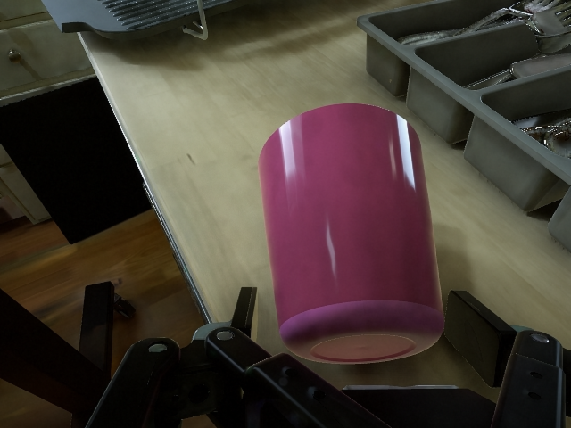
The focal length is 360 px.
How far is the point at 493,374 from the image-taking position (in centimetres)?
12.2

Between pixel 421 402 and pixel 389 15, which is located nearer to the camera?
pixel 421 402

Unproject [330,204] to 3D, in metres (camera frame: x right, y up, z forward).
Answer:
(0.015, 0.003, 0.122)

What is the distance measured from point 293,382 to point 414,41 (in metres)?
0.30

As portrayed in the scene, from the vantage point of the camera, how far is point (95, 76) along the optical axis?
43.94 inches

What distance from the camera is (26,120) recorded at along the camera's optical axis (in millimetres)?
1022

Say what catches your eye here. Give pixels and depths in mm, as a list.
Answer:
- pink cup (321, 196): 125 mm

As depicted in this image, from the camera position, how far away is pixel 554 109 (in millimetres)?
241

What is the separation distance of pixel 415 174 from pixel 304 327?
0.07 m

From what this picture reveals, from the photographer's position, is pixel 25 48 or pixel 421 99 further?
pixel 25 48

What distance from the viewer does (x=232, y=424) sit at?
0.339ft

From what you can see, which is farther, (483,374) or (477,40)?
(477,40)

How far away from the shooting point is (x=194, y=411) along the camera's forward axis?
4.05 inches

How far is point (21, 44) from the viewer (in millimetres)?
976

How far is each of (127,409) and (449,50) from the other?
0.912 ft

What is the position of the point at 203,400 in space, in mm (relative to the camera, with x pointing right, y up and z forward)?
(-23, -54, 103)

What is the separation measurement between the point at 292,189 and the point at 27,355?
69.8cm

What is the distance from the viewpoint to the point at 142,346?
10.1 cm
